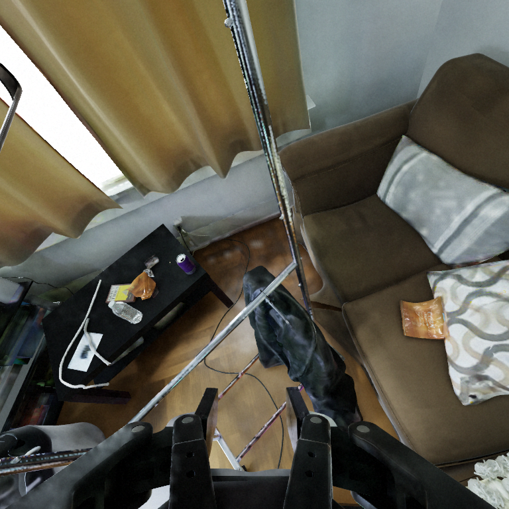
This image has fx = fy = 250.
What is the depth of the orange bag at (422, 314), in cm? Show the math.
Physical size ≈ 12.8 cm
Endpoints: (421, 302), (425, 337)
Apparent size = √((425 − 421)² + (337 − 302)²) = 35 px
Distance = focal length × physical size ÷ apparent size = 250 × 12.8 ÷ 35 = 91.4 cm
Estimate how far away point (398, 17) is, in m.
1.188
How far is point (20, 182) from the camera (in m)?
1.092
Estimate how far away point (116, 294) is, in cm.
138.3
